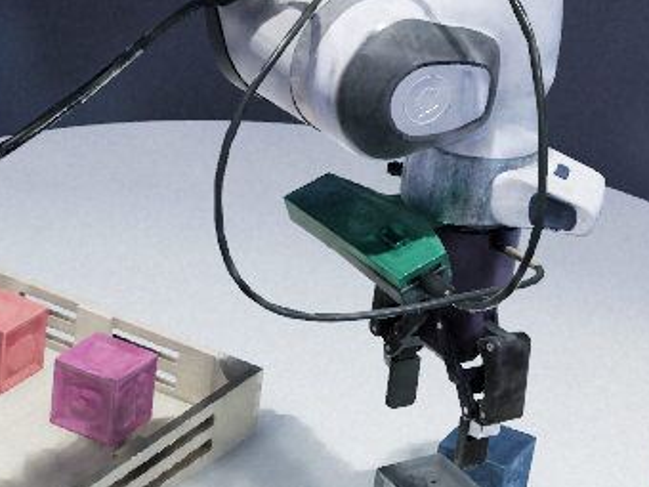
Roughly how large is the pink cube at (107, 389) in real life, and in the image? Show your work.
Real size: about 8.0 cm
Edges: (53, 369), (152, 407)
Size in pixels = sqrt((152 - 53)^2 + (407 - 369)^2) = 106 px
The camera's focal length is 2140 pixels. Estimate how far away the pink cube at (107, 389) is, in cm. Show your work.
Distance from the camera = focal length * real size / size in pixels = 2140 * 8.0 / 106 = 161.5 cm
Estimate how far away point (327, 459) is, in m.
1.568
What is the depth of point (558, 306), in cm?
186.5
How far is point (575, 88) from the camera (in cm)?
229.1
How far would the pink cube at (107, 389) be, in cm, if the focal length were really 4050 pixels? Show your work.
Distance from the camera = focal length * real size / size in pixels = 4050 * 8.0 / 106 = 305.7 cm
